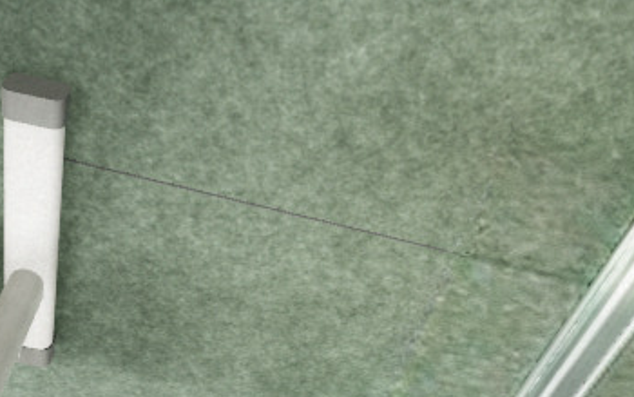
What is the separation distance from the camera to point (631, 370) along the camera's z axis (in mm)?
991

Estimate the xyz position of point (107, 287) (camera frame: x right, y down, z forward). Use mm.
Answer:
(-266, 113, 917)

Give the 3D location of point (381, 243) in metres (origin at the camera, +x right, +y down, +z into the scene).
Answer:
(0.074, 0.053, 0.866)

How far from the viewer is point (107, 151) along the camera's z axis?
791 mm

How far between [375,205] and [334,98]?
14.6 cm

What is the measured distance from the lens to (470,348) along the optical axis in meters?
0.972

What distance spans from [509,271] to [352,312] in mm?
198

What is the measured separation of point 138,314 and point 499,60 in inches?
21.47

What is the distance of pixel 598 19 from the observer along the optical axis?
27.38 inches

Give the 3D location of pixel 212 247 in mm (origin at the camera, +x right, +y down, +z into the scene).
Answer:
(-125, 59, 873)

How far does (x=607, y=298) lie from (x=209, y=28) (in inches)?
21.09

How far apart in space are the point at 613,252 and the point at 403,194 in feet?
0.836

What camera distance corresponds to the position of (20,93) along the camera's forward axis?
27.77 inches

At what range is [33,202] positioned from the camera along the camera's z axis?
0.789 metres

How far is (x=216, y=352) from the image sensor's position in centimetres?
98.8

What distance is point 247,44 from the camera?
0.712m

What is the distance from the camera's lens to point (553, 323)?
0.941 m
